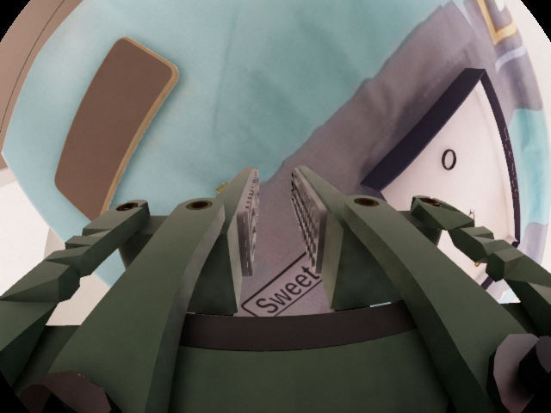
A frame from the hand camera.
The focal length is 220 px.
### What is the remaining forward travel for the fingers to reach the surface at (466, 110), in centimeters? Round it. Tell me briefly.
Around 6 cm to go.

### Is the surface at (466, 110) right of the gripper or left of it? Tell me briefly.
From what I can see, right.

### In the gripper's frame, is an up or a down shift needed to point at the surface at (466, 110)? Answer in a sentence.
In the tool frame, pointing straight at the surface at (466, 110) requires the gripper to move up.

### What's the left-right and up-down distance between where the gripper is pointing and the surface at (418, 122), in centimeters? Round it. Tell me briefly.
13 cm right and 5 cm up, then it's aligned.

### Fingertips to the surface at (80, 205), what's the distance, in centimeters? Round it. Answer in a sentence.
That's about 19 cm.

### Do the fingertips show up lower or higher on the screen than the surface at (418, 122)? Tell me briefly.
In the shot, the fingertips appear lower than the surface at (418, 122).

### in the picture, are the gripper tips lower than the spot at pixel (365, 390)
No.

